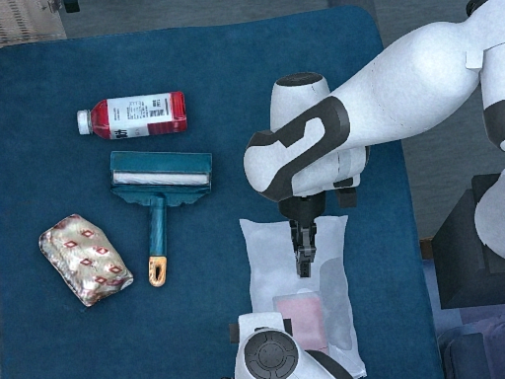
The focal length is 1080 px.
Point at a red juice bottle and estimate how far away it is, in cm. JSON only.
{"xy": [129, 113], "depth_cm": 180.3}
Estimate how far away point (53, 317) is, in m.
1.75
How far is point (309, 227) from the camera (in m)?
1.64
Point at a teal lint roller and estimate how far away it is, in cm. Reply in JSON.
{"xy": [139, 176], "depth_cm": 178.4}
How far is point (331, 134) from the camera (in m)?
1.32
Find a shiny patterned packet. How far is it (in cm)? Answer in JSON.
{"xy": [83, 247], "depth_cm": 175.4}
